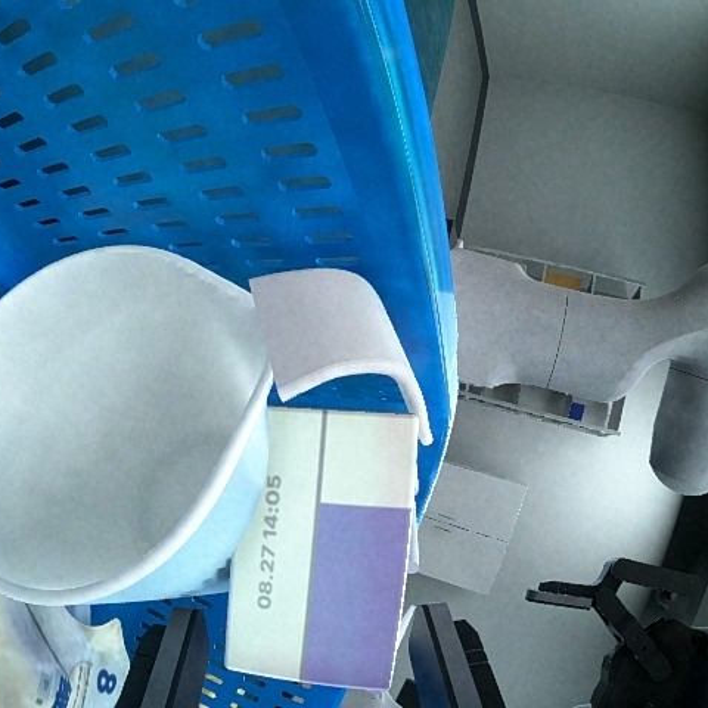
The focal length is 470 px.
Query: The cup @ [58, 412] is on the left or the right of the end effector?
(a) left (b) right
Result: (a) left
Query: Estimate how far the surface at [239, 233] sits to the left or right of the gripper tips. [cm]
Result: Left by 1.5 centimeters
Query: From where the fingers are now, what move reaches the surface at [143, 390]? Give all three directions.
(a) left by 5.4 centimeters, up by 4.5 centimeters, forward by 6.0 centimeters (b) right by 5.4 centimeters, up by 4.5 centimeters, forward by 6.0 centimeters (c) left by 5.4 centimeters, down by 4.5 centimeters, forward by 6.0 centimeters (d) right by 5.4 centimeters, down by 4.5 centimeters, forward by 6.0 centimeters
Result: (a) left by 5.4 centimeters, up by 4.5 centimeters, forward by 6.0 centimeters
Query: teleop check: sideways distance from claw to the surface at [269, 192]? [cm]
Result: Left by 0.8 centimeters
Query: Determine the axial distance between the fingertips and the cup @ [58, 412].
(a) 7.5 centimeters (b) 3.8 centimeters
Result: (b) 3.8 centimeters
Query: Tell me the along-axis distance from the gripper's tips to the surface at [239, 233].
(a) 1.8 centimeters (b) 3.2 centimeters
Result: (a) 1.8 centimeters
